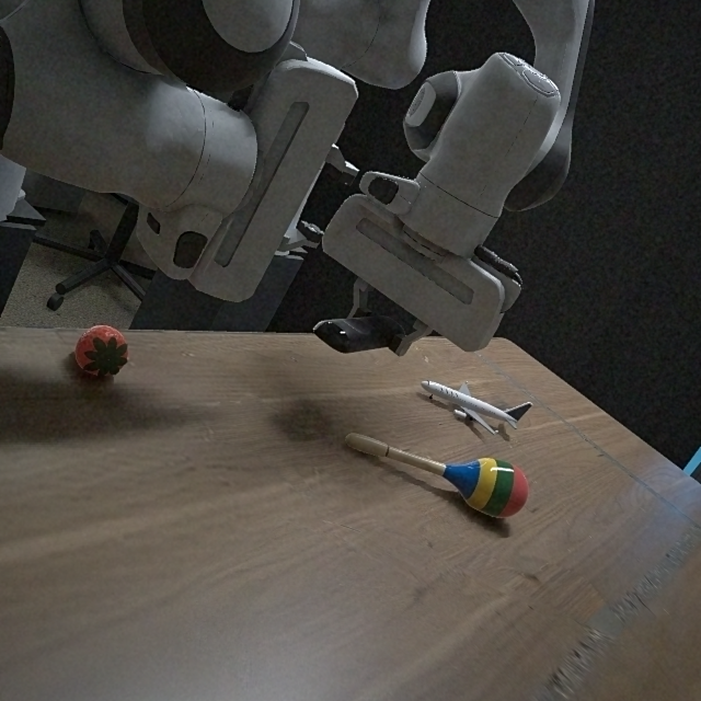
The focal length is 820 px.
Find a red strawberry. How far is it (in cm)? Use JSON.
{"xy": [105, 358], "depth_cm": 66.9}
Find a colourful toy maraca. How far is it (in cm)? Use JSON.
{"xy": [504, 497], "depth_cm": 80.7}
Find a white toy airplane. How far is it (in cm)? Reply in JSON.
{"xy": [479, 406], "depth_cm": 105.3}
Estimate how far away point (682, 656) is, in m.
0.790
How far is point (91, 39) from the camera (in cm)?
51.1
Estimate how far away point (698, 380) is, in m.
2.418
